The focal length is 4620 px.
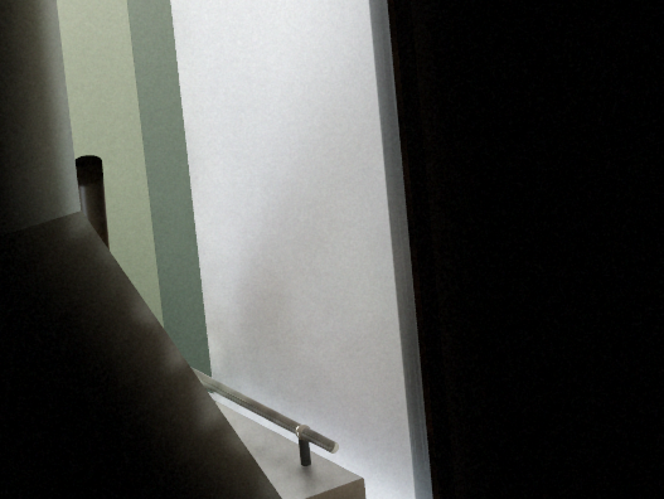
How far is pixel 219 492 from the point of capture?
12.504 ft

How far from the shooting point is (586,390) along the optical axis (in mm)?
4012

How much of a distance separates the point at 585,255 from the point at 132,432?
46.4 centimetres

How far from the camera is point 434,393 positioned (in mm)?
3914

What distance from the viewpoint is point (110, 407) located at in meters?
3.73

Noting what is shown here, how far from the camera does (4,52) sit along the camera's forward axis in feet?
11.76

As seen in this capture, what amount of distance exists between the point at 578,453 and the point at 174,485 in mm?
421

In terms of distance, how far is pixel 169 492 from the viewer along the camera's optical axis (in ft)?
12.41

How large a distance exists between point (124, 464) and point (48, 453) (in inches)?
2.94

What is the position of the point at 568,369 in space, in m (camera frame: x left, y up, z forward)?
(-0.205, -0.104, 3.995)

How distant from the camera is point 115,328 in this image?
3.71 m

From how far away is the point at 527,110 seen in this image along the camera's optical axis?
3.89m

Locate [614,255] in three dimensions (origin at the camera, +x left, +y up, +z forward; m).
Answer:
(-0.244, -0.005, 3.991)

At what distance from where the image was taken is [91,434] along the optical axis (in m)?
3.72

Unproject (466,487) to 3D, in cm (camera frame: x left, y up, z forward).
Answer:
(-11.6, -20.4, 396.2)
